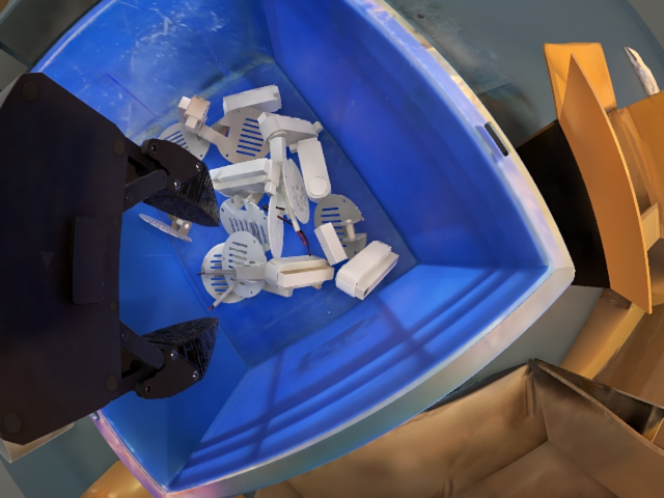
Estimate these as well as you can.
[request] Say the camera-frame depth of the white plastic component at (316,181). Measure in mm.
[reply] 304 mm
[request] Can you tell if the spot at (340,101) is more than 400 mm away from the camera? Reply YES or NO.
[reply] NO
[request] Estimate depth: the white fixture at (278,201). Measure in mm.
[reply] 299 mm
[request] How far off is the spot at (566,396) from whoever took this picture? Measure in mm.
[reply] 245 mm
